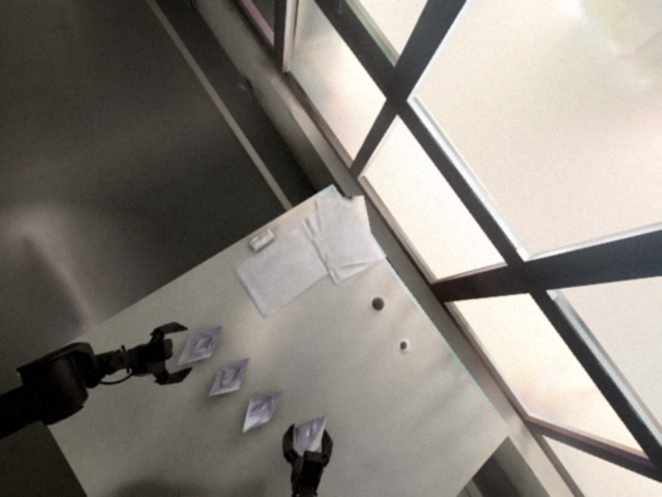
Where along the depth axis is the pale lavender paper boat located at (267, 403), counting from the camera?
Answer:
97.7 cm.
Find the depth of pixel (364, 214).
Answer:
It's roughly 124.0 cm from the lens.
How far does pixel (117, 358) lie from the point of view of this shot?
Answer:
Approximately 66.2 cm.
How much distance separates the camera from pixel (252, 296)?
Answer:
106.8 cm.
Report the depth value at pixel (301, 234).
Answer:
It's about 116.4 cm away.
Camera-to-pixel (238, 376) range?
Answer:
It's roughly 98.8 cm from the lens.
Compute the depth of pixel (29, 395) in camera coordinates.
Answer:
Maybe 54.3 cm.
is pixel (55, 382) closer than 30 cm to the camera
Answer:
no
